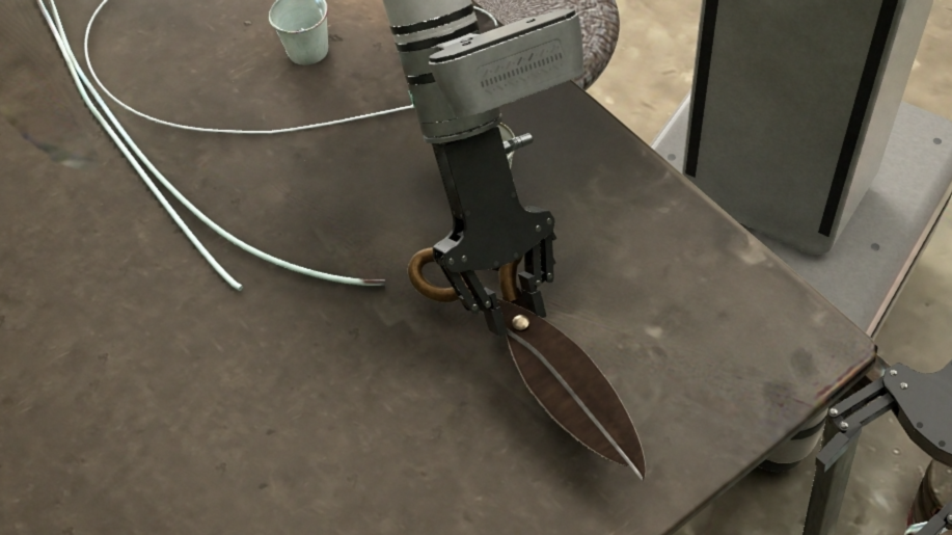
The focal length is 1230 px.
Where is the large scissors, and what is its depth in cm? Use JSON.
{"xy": [533, 355], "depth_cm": 88.4}
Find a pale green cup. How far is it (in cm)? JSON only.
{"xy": [291, 18], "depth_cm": 111.4}
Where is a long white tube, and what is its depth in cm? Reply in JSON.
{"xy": [291, 266], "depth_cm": 97.9}
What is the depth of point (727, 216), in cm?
99.3
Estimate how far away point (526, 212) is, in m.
0.868
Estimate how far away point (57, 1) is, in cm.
118.3
